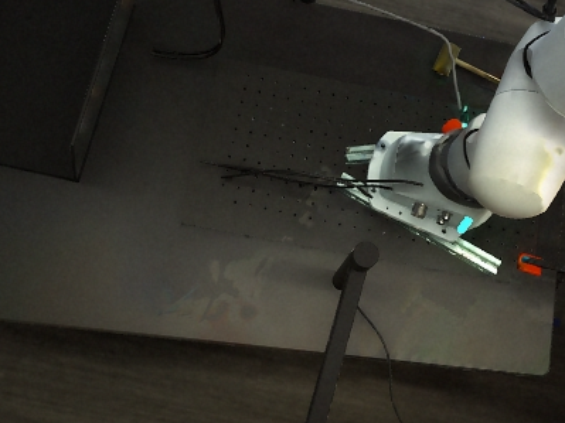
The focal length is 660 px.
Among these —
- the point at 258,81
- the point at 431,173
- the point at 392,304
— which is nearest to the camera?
the point at 431,173

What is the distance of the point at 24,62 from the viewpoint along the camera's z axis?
45.11 inches

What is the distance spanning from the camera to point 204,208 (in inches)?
43.35

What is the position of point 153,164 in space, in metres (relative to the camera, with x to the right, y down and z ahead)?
(-0.216, -0.079, 1.132)

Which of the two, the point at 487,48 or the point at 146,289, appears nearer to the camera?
the point at 146,289

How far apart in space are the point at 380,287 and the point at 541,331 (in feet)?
0.93

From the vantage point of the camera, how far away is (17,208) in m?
1.11

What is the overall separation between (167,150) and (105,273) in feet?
0.75

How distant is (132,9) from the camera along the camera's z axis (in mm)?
1175

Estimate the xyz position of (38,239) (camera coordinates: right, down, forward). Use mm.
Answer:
(-391, 45, 1102)

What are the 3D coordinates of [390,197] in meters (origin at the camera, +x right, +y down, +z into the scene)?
(0.173, -0.023, 1.041)

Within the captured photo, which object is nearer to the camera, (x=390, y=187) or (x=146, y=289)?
(x=390, y=187)

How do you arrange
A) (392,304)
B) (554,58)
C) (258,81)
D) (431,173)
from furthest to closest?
(258,81) → (392,304) → (431,173) → (554,58)

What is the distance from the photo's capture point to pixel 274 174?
111.6 centimetres

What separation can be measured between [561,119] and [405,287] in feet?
1.54

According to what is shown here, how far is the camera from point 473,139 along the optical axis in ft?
2.52

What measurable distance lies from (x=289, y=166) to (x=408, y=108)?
0.24 m

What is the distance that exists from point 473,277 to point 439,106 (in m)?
0.31

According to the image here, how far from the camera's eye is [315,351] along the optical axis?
1.07 metres

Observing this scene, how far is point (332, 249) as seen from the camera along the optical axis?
42.89 inches

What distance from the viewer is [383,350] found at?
1068 mm

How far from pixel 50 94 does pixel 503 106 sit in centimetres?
76.4

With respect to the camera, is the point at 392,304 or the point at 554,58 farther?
the point at 392,304
